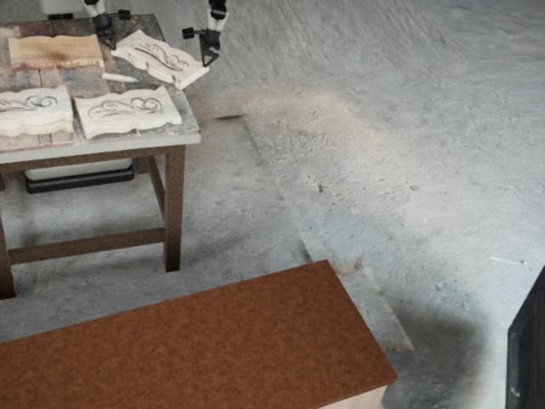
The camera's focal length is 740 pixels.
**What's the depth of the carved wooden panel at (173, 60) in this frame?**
9.3 ft

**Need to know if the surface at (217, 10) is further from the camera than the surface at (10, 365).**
Yes

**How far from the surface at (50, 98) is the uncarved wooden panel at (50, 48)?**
1.2 ft

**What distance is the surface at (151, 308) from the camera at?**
7.1 ft

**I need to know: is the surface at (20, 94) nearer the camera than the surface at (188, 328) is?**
No

